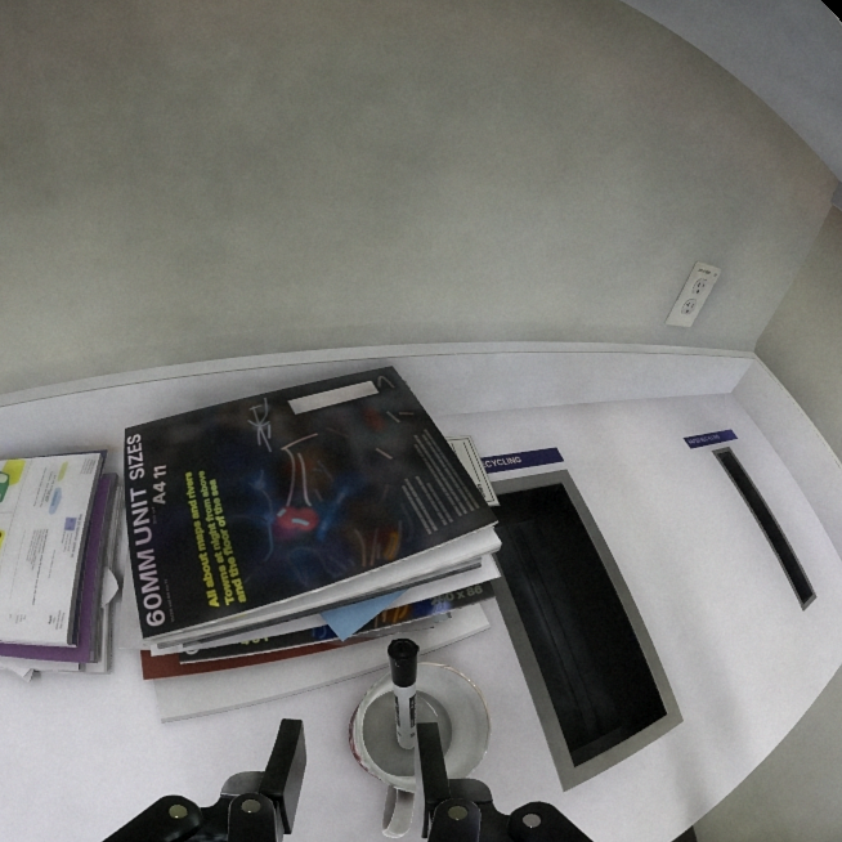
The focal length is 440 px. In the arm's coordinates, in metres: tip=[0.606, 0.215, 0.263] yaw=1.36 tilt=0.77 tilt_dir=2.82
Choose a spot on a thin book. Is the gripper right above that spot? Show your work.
Thin book: pixel (8, 550)
Spot straight below the gripper: (340, 747)
Error right in the image ~ -0.346 m
Error up in the image ~ 0.122 m
Image right, in the arm's axes = (cos(yaw), sin(yaw)) = (cos(1.36), sin(1.36)) = (0.209, 0.978)
Image up, in the arm's axes = (-sin(yaw), cos(yaw)) = (-0.978, 0.209)
Move = error right * image right + error up * image up = -0.346 * (0.209, 0.978) + 0.122 * (-0.978, 0.209) = (-0.192, -0.313) m
Target = tip + move = (0.606, 0.215) + (-0.192, -0.313) = (0.414, -0.098) m
Length of the move = sqrt((-0.192)**2 + (-0.313)**2) = 0.367 m
Lined up (within 0.02 m)? 0.367 >= 0.02, so no
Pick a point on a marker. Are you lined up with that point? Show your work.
Marker: pixel (406, 739)
Spot straight below the gripper: (340, 747)
Error right in the image ~ 0.050 m
Error up in the image ~ 0.007 m
Image right, in the arm's axes = (cos(yaw), sin(yaw)) = (cos(1.36), sin(1.36)) = (0.209, 0.978)
Image up, in the arm's axes = (-sin(yaw), cos(yaw)) = (-0.978, 0.209)
Move = error right * image right + error up * image up = 0.050 * (0.209, 0.978) + 0.007 * (-0.978, 0.209) = (0.004, 0.050) m
Target = tip + move = (0.606, 0.215) + (0.004, 0.050) = (0.610, 0.265) m
Length of the move = sqrt(0.004**2 + 0.050**2) = 0.050 m
Lined up (within 0.02 m)? 0.050 >= 0.02, so no
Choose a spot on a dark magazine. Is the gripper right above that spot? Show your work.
Dark magazine: pixel (303, 529)
Spot straight below the gripper: (340, 747)
Error right in the image ~ -0.036 m
Error up in the image ~ 0.151 m
Image right, in the arm's axes = (cos(yaw), sin(yaw)) = (cos(1.36), sin(1.36)) = (0.209, 0.978)
Image up, in the arm's axes = (-sin(yaw), cos(yaw)) = (-0.978, 0.209)
Move = error right * image right + error up * image up = -0.036 * (0.209, 0.978) + 0.151 * (-0.978, 0.209) = (-0.155, -0.004) m
Target = tip + move = (0.606, 0.215) + (-0.155, -0.004) = (0.451, 0.211) m
Length of the move = sqrt((-0.155)**2 + (-0.004)**2) = 0.155 m
Lined up (within 0.02 m)? 0.155 >= 0.02, so no
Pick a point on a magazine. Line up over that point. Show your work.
Magazine: pixel (111, 552)
Spot straight below the gripper: (340, 747)
Error right in the image ~ -0.239 m
Error up in the image ~ 0.154 m
Image right, in the arm's axes = (cos(yaw), sin(yaw)) = (cos(1.36), sin(1.36)) = (0.209, 0.978)
Image up, in the arm's axes = (-sin(yaw), cos(yaw)) = (-0.978, 0.209)
Move = error right * image right + error up * image up = -0.239 * (0.209, 0.978) + 0.154 * (-0.978, 0.209) = (-0.201, -0.202) m
Target = tip + move = (0.606, 0.215) + (-0.201, -0.202) = (0.405, 0.013) m
Length of the move = sqrt((-0.201)**2 + (-0.202)**2) = 0.285 m
Lined up already (within 0.02 m)? 0.285 >= 0.02, so no
